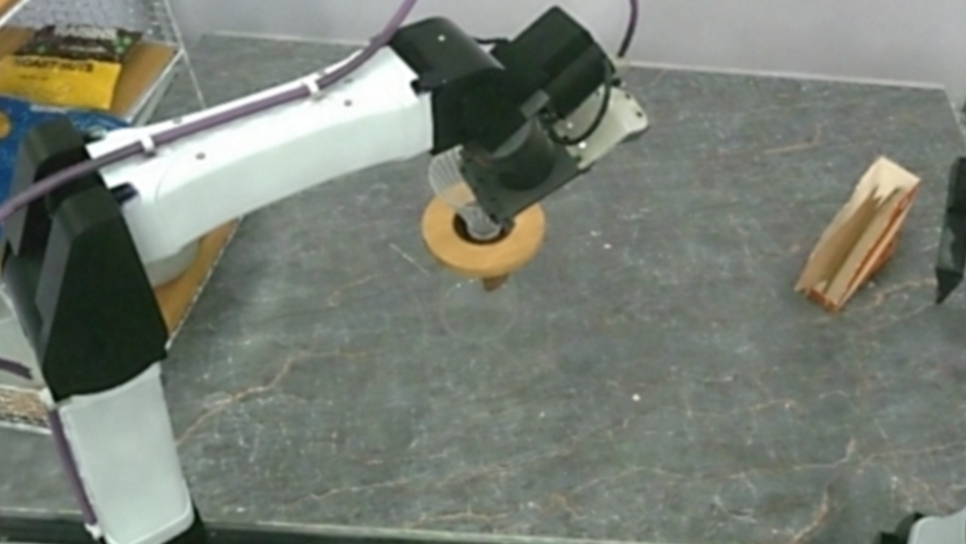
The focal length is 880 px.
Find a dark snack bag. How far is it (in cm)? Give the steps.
Pixel: (60, 41)
Endpoints: (27, 38), (133, 47)
Size in the image = √((133 - 27)² + (47 - 38)²) = 106 px
Physical size ≈ 10.2 cm
Depth = focal length · physical size / size in the image = 880 · 10.2 / 106 = 84.7 cm
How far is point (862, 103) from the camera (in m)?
1.283
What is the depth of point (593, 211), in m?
1.096
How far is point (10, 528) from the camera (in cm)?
79.3
